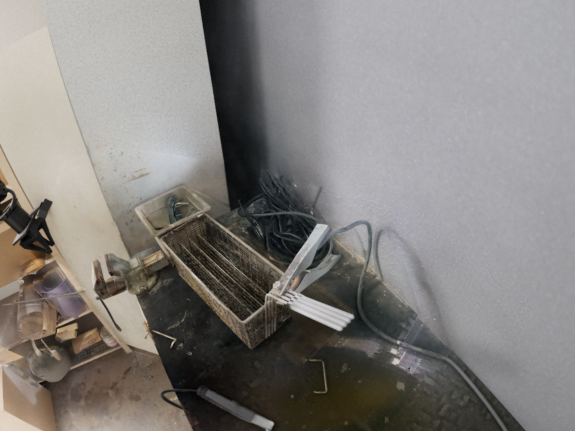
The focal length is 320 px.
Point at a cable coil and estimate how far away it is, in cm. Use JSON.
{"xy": [277, 233], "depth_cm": 95.6}
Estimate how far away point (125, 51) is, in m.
0.674
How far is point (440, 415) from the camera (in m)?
0.573
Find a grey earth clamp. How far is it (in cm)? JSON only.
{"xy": [307, 250], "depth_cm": 62.8}
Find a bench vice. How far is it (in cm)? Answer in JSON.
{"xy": [128, 272], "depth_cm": 87.9}
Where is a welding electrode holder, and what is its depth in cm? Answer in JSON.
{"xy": [215, 397], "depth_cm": 62.2}
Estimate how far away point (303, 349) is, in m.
0.742
